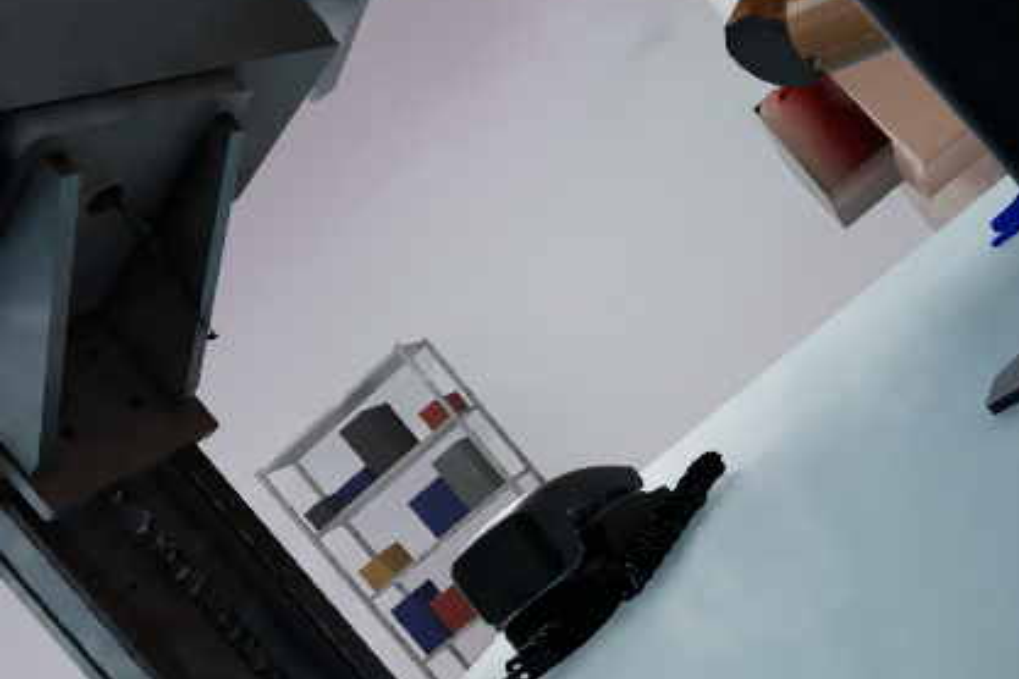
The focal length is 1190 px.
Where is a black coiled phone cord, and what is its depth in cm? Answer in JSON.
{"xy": [687, 489], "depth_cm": 64.5}
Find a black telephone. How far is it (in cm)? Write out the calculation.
Position in the image: (541, 558)
Edges: (521, 496), (576, 568)
Apparent span = √((576 − 521)² + (568 − 496)²) = 91 px
Physical span ≈ 4.2 cm
Depth = focal length × physical span / apparent span = 1190 × 4.2 / 91 = 54.9 cm
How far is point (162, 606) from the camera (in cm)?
79.8
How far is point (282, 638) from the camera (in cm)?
84.5
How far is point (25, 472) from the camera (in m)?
0.709
